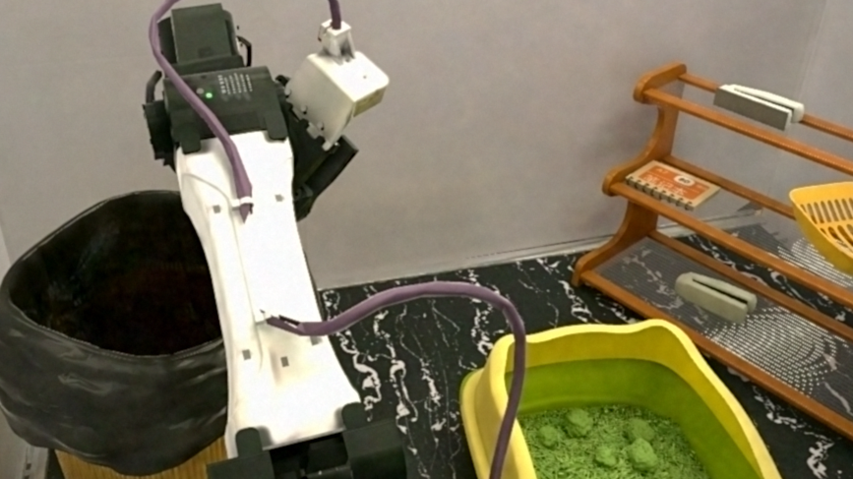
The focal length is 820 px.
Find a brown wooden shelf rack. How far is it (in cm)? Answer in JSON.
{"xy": [761, 232], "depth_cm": 106.4}
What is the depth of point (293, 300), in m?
0.425
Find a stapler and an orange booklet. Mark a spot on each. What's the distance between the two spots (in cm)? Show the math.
Stapler: at (744, 304), depth ≈ 109.9 cm
Orange booklet: at (686, 193), depth ≈ 113.3 cm
Offset across the image ≈ 16.0 cm
Depth offset = 113.3 − 109.9 = 3.4 cm
Straight-line distance = √(offset across the image² + depth offset²) = √(16.0² + 3.4²) = 16.4 cm
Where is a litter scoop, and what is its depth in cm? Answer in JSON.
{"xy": [841, 258], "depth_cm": 74.9}
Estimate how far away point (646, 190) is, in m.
1.152
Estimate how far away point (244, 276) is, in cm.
42.9
